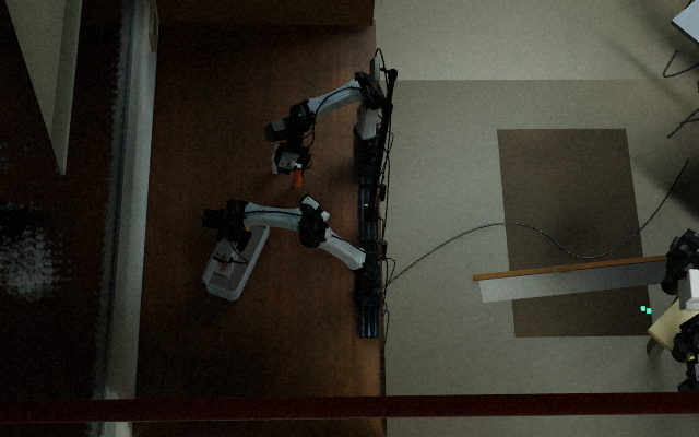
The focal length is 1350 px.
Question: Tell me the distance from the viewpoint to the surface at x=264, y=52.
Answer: ~4.98 m

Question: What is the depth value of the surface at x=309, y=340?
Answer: ~4.46 m

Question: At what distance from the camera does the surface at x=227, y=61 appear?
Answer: ~4.95 m

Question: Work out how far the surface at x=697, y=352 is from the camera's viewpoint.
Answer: ~4.25 m

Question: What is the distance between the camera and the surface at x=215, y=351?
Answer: ~4.43 m

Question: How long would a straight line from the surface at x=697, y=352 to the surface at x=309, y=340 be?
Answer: ~1.24 m

